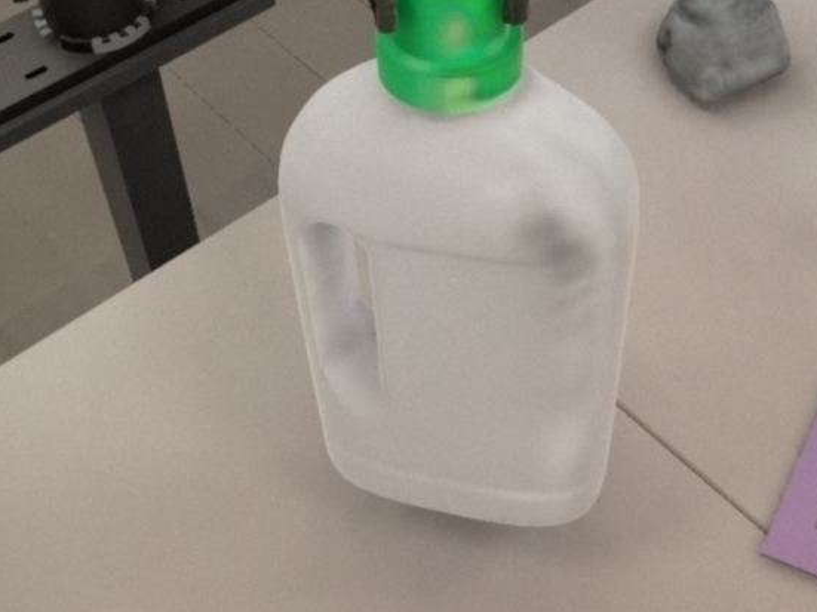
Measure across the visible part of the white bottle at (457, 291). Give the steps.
Actual size ≈ 12.0 cm
Edge pixels: (295, 285), (630, 299)
Apparent size = √((630 - 295)² + (299 - 285)²) = 335 px
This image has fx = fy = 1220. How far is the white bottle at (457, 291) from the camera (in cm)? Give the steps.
Depth = focal length × actual size / apparent size = 1220 × 12.0 / 335 = 43.7 cm
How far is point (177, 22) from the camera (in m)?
0.76
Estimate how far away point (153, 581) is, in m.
0.55
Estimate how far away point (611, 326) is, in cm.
42.8
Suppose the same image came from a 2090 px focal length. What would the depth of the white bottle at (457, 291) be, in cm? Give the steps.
Depth = focal length × actual size / apparent size = 2090 × 12.0 / 335 = 74.9 cm
